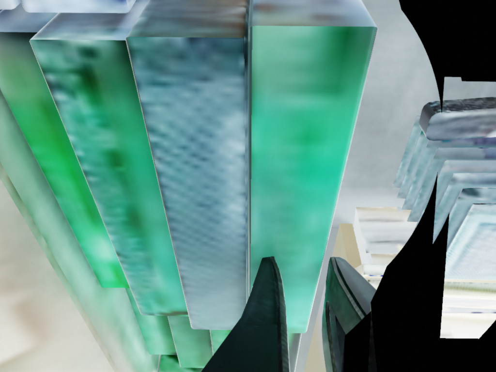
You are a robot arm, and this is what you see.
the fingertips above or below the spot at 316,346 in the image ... Above.
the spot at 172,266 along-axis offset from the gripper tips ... 0.015m.
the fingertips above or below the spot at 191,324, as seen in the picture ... Above.
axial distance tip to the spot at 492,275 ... 0.189m.
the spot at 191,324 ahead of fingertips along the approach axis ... 0.014m.
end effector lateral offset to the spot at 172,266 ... 0.040m to the left.
